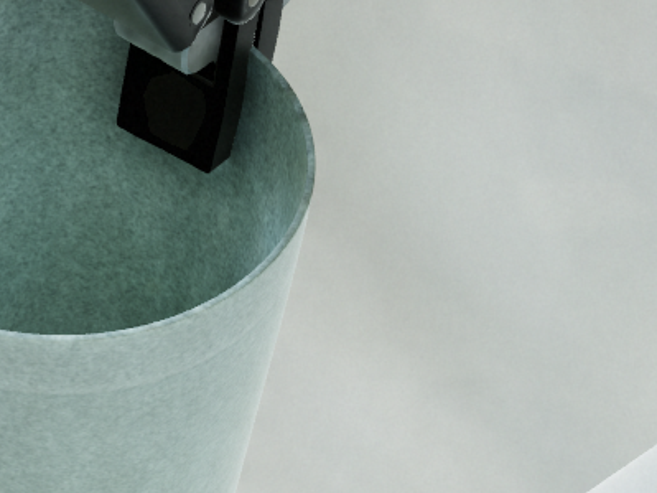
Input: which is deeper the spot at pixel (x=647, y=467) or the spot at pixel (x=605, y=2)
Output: spot at pixel (x=605, y=2)
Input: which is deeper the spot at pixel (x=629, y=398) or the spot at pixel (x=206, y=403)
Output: spot at pixel (x=629, y=398)
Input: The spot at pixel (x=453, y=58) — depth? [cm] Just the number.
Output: 73.9
